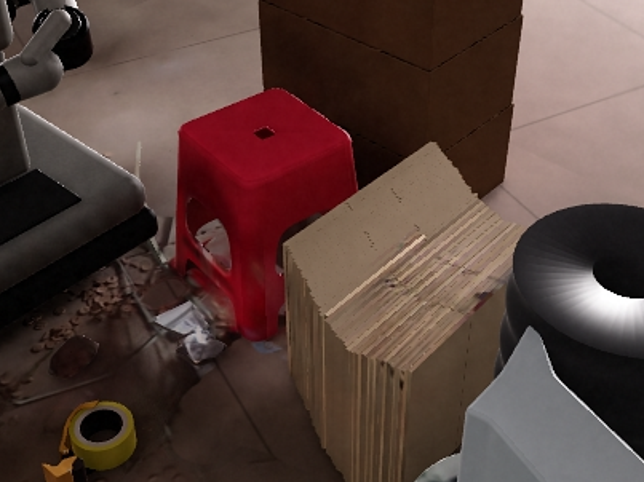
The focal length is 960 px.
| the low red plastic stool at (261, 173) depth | 1.7 metres |
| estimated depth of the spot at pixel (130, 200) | 1.9 metres |
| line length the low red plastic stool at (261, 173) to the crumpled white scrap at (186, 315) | 0.4 metres |
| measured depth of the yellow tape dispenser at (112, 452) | 1.6 metres |
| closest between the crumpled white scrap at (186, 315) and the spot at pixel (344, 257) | the spot at pixel (344, 257) |
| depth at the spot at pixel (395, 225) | 1.6 metres |
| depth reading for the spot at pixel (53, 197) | 1.9 metres |
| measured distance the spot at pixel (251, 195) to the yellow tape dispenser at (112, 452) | 0.5 metres |
